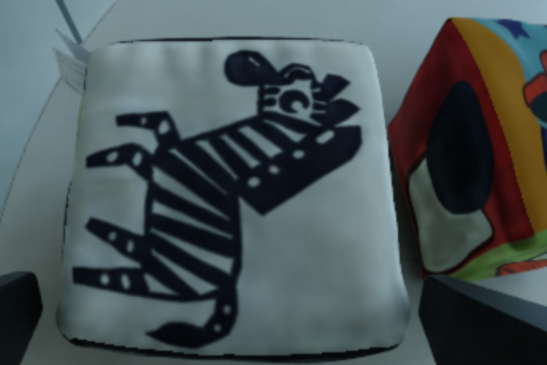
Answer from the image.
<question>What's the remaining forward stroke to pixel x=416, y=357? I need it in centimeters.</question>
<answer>Approximately 5.1 centimeters.</answer>
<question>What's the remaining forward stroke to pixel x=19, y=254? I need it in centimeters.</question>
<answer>Approximately 7.4 centimeters.</answer>
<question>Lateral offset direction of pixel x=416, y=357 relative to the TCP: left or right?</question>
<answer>Right.</answer>
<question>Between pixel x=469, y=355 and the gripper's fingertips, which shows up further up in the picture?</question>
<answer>The gripper's fingertips.</answer>
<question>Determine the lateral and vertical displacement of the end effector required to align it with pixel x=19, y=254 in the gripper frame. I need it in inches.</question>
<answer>Left: 3.9 inches and down: 0.9 inches.</answer>
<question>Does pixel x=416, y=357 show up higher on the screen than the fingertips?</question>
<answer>No.</answer>
